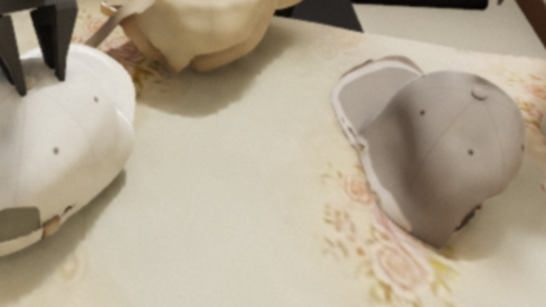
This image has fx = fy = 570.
Which one is more in the foreground, the beige cap @ [222, 3] or the white cap @ [61, 135]? Answer in a sentence. For the beige cap @ [222, 3] versus the white cap @ [61, 135], closer to the camera is the white cap.
I'm wondering how far the surface at [33, 149] is from the beige cap @ [222, 3]. Give it in centimetres. Answer in a sentence. The direct distance between the beige cap @ [222, 3] and the surface at [33, 149] works out to 28.6 centimeters.
Of the surface at [206, 3] and the surface at [104, 125], which one is farther from the camera? Answer in a sentence. Between the surface at [104, 125] and the surface at [206, 3], the one lying at greater depth is the surface at [206, 3].
Need to know if the surface at [139, 26] is further from the camera than the surface at [33, 149]. Yep
